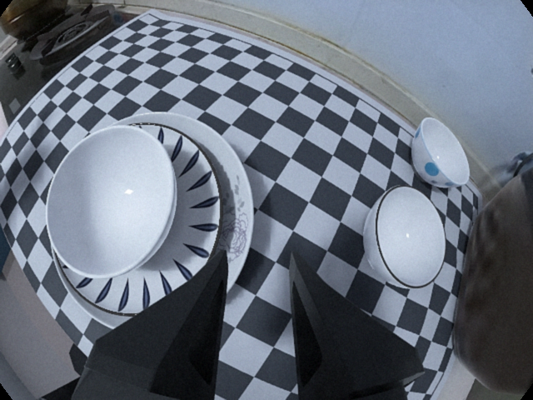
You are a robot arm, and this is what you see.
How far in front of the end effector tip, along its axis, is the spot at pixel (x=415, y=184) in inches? 7.3 inches
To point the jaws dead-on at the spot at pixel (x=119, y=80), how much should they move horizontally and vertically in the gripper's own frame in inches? 9.5 inches left, 4.7 inches up
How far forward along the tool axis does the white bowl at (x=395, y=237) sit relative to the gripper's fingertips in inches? 4.4 inches
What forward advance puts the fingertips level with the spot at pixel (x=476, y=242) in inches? 3.5 inches
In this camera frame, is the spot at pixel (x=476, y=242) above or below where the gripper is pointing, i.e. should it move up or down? down
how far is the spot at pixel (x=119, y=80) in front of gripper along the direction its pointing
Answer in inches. 10.3 inches
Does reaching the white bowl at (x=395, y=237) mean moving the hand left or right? right
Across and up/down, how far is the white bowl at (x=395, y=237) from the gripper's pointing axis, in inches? 6.5 inches right, 3.2 inches down
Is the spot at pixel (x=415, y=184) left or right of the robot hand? right
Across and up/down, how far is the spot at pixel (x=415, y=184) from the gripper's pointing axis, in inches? 9.3 inches right, 1.7 inches down
